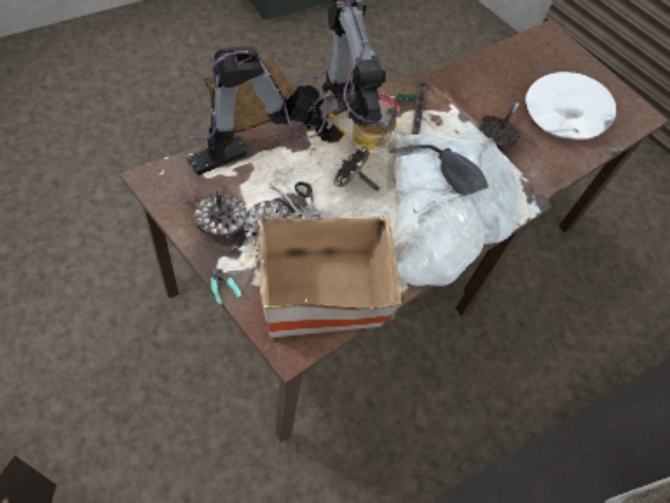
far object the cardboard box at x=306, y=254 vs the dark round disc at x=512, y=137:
The dark round disc
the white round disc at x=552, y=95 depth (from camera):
2.45 metres
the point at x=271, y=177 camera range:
2.11 metres
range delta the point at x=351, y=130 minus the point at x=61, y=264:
-0.54 metres
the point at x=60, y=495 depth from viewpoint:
2.32 metres
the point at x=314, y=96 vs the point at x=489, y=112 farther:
The point at x=489, y=112
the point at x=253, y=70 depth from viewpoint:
1.77 metres
